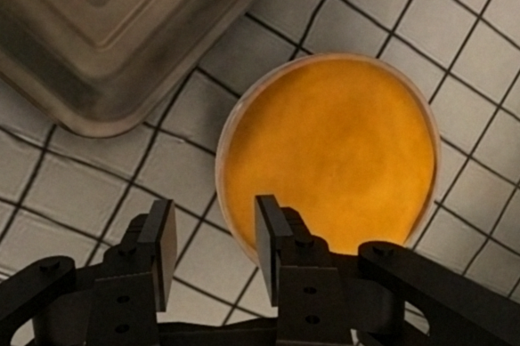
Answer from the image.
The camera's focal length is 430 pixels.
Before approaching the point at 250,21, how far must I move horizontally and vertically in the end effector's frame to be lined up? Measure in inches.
Go 0.8 inches to the right and 3.0 inches up.
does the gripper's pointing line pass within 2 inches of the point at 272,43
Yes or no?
No.
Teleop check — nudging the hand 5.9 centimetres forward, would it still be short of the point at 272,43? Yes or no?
Yes.
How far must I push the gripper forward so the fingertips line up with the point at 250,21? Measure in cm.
Around 10.7 centimetres forward.
